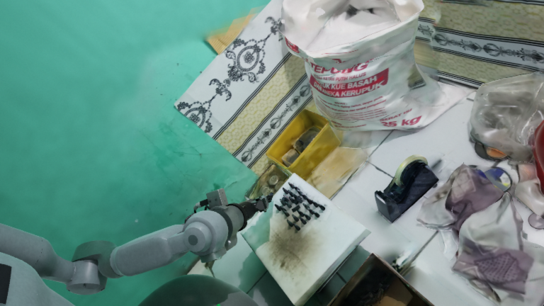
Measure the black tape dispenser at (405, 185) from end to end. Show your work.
Real size ≈ 17.7 cm
Opposite edges: (380, 211), (427, 164)
Size in pixels = √((427 - 380)² + (211 - 164)²) = 66 px
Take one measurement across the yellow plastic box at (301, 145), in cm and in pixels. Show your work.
Real size ≈ 21.1 cm
Opposite edges: (281, 166), (328, 120)
Size in pixels = √((328 - 281)² + (166 - 120)²) = 66 px
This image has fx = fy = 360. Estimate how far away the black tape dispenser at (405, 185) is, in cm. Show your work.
Distance from the camera = focal length · real size / size in pixels = 360 · 17.7 / 66 = 96.5 cm
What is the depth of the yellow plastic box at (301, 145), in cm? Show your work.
Distance from the camera = focal length · real size / size in pixels = 360 · 21.1 / 66 = 115.1 cm
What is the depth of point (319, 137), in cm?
115.5
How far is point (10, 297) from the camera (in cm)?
51.5
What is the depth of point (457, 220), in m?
0.830
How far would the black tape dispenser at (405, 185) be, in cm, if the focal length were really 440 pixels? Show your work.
Distance from the camera = focal length · real size / size in pixels = 440 · 17.7 / 66 = 118.0 cm
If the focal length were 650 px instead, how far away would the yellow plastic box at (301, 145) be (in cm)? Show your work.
Distance from the camera = focal length · real size / size in pixels = 650 · 21.1 / 66 = 207.8 cm
